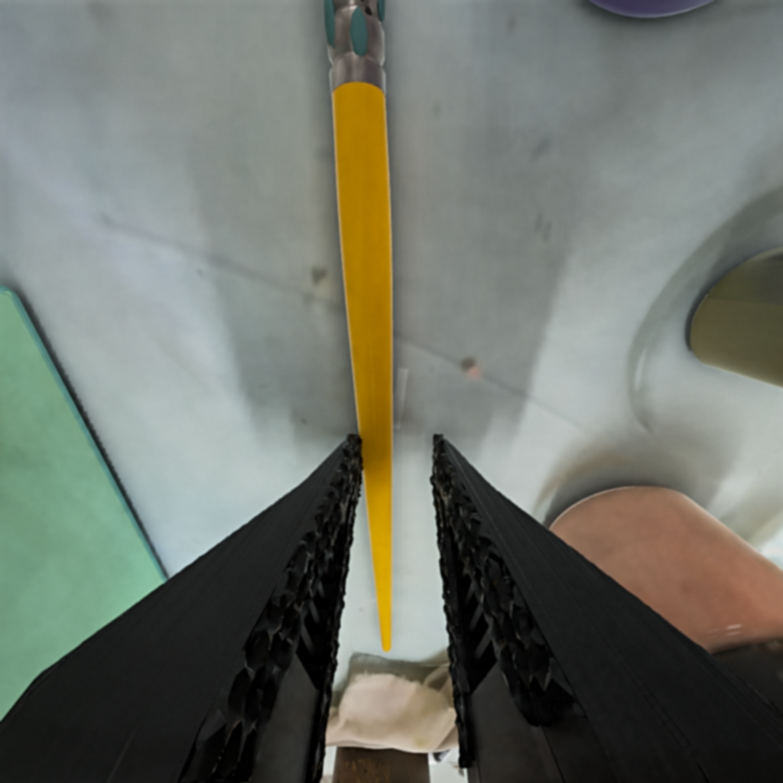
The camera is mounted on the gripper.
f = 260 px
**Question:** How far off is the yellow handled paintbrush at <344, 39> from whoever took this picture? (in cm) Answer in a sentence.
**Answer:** The yellow handled paintbrush at <344, 39> lies at roughly 5.2 centimeters from the camera.

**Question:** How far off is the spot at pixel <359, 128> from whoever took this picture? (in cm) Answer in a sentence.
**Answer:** The spot at pixel <359, 128> lies at roughly 5.7 centimeters from the camera.

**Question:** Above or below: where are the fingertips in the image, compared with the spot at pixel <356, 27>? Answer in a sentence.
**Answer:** In the image, the fingertips are below the spot at pixel <356, 27>.

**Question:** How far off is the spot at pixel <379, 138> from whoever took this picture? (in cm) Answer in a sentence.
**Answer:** The spot at pixel <379, 138> lies at roughly 5.9 centimeters from the camera.

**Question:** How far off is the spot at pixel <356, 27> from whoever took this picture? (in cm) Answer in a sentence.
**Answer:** The spot at pixel <356, 27> lies at roughly 5.0 centimeters from the camera.

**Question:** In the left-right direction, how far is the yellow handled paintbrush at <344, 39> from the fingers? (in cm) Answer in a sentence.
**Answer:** The left/right displacement of the yellow handled paintbrush at <344, 39> relative to the tool tip is 1.1 centimeters to the left.

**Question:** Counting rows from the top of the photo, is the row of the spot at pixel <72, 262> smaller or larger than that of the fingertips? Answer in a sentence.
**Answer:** The row number is smaller for the spot at pixel <72, 262>.

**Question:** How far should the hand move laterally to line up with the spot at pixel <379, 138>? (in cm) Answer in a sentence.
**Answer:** I need to move sideways to line up with the spot at pixel <379, 138>, and the move is 0.5 centimeters to the left.

